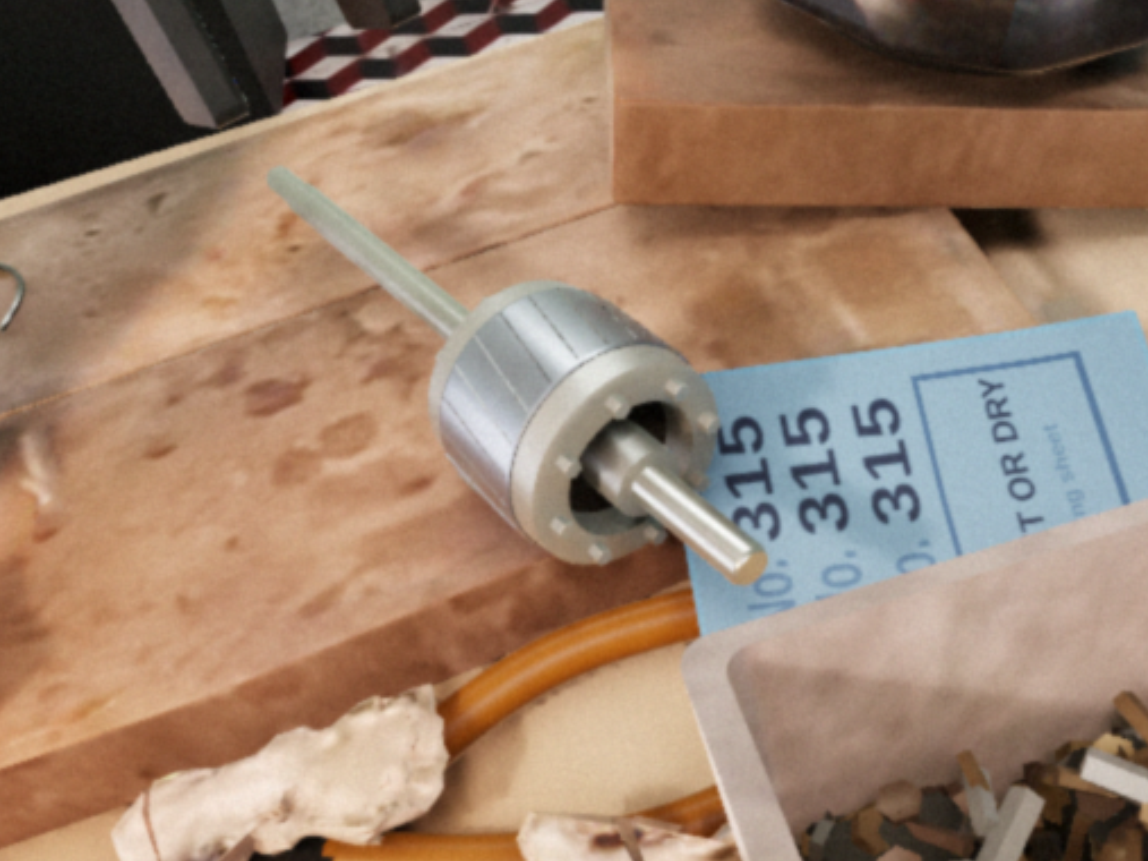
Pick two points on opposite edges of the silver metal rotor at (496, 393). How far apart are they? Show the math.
Physical size ≈ 4.0 cm
Edges: (444, 449), (591, 292)
Apparent size = sqrt((591 - 444)^2 + (449 - 292)^2) = 215 px
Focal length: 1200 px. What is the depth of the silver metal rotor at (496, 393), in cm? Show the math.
Distance = focal length * physical size / apparent size = 1200 * 4.0 / 215 = 22.3 cm
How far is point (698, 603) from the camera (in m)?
0.234
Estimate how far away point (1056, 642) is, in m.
0.155
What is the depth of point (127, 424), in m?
0.289
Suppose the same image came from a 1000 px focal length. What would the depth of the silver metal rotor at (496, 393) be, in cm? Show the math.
Distance = focal length * physical size / apparent size = 1000 * 4.0 / 215 = 18.6 cm
